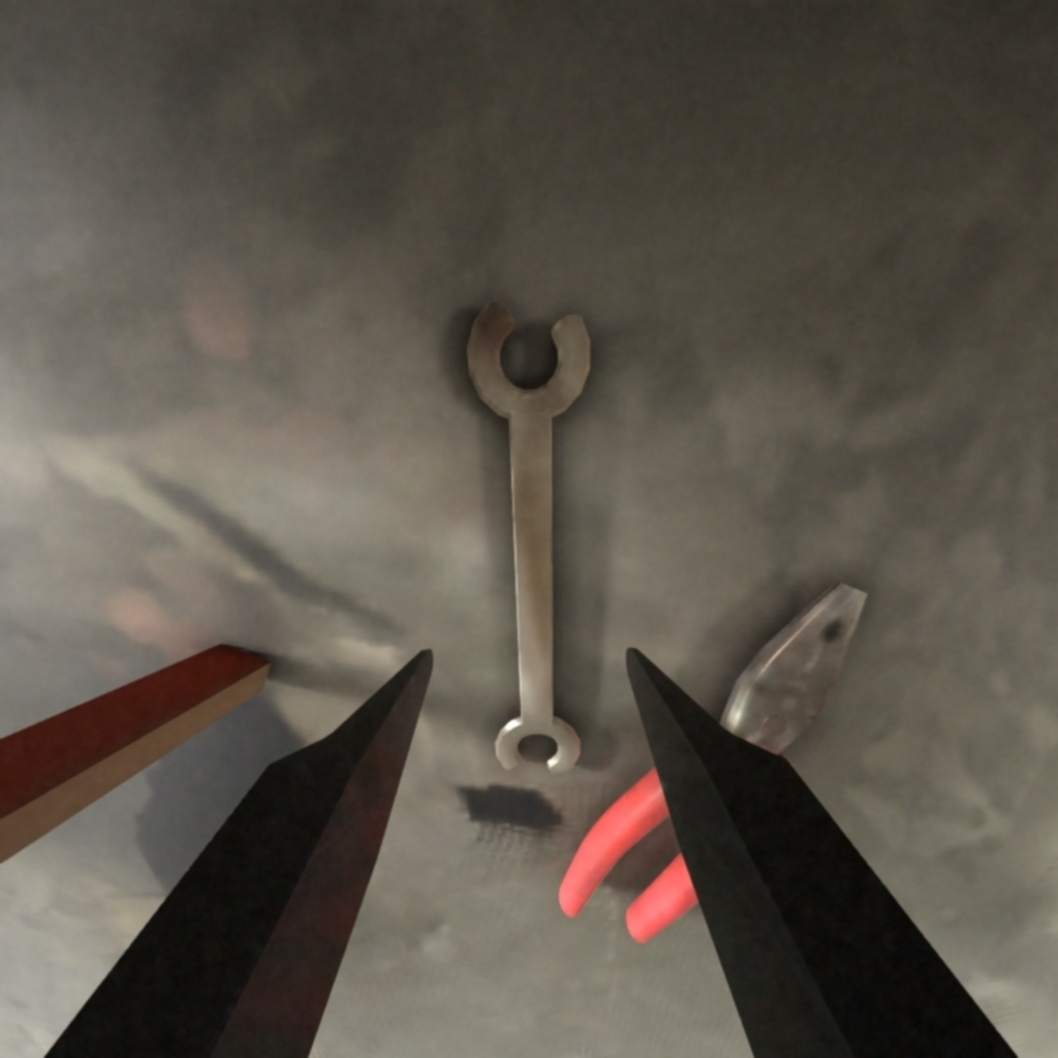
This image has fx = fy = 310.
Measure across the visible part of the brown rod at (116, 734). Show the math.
True size: about 2.6 cm
Endpoints: (93, 698), (140, 770)
Size in the image = sqrt((140 - 93)^2 + (770 - 698)^2) = 86 px
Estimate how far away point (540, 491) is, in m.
0.104
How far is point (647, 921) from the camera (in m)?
0.155
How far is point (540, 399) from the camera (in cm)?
9.6
